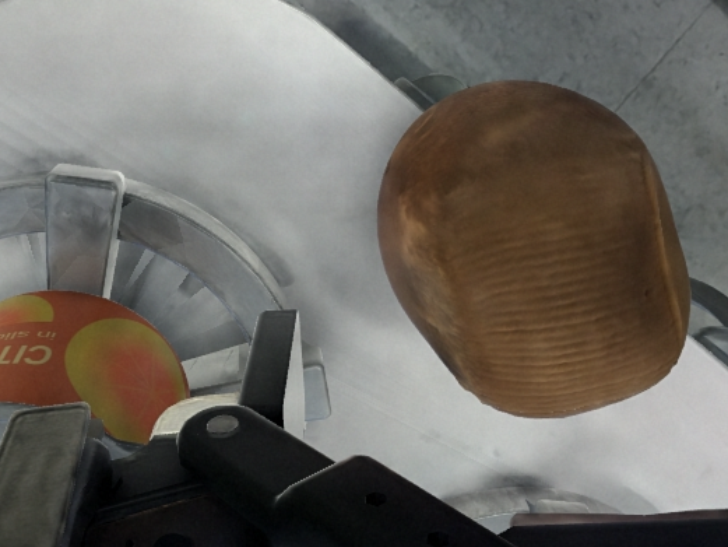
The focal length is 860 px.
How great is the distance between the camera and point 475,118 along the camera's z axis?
0.617 feet

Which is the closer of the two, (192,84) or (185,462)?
(185,462)

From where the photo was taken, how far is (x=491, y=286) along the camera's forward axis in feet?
0.592

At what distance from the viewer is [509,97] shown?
0.627 feet

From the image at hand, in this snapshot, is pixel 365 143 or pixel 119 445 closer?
pixel 119 445

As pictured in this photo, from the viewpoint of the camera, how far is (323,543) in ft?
0.291

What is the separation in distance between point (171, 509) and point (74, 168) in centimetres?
12.6

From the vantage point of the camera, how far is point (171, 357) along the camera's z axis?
0.216 meters

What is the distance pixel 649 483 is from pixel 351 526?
0.226m

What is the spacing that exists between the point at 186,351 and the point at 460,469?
0.096 m

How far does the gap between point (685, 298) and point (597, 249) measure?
33 millimetres

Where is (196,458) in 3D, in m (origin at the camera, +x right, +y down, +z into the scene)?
(-0.021, 0.023, 0.108)

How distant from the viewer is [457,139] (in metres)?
0.186

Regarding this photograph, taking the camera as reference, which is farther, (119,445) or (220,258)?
(220,258)

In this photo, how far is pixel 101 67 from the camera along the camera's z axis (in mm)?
220

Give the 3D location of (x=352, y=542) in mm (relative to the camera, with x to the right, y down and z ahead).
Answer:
(-1, 27, 85)

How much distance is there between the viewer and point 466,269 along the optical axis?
0.180m
